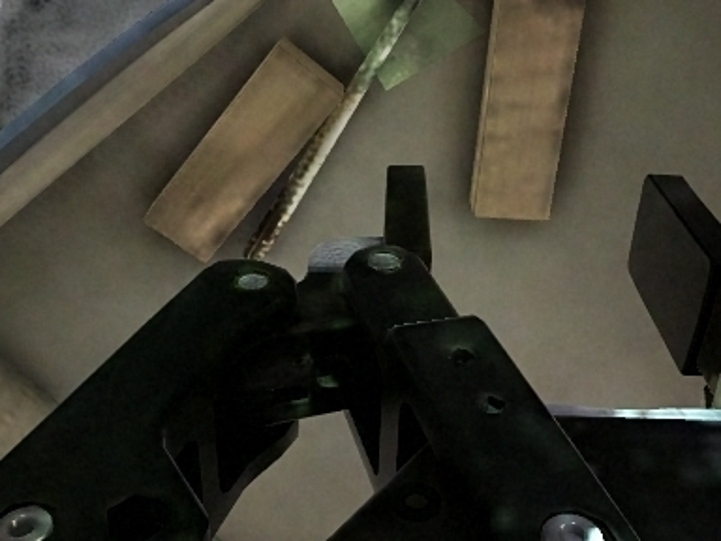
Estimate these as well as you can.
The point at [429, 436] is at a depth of 0.09 metres.
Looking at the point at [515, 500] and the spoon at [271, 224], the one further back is the spoon at [271, 224].
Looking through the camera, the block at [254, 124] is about 0.27 metres away.
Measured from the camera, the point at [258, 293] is 0.11 metres away.
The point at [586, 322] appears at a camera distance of 0.32 metres.
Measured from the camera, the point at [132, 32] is 0.16 metres away.
